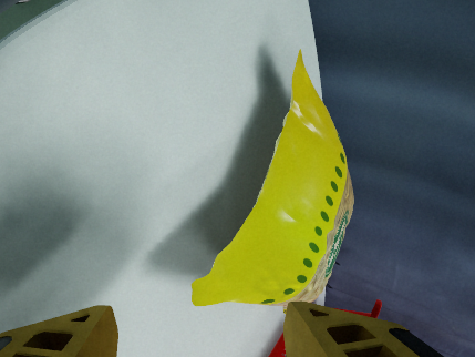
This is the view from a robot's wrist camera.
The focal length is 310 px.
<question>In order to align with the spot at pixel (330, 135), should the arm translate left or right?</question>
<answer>right</answer>
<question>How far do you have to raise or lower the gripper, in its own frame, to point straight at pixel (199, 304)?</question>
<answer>2 cm down</answer>
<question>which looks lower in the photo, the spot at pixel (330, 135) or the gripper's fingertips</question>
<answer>the gripper's fingertips</answer>
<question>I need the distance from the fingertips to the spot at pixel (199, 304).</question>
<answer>4 cm</answer>
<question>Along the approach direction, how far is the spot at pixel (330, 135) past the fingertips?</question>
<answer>10 cm</answer>
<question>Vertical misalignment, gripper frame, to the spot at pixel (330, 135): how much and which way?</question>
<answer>3 cm up</answer>
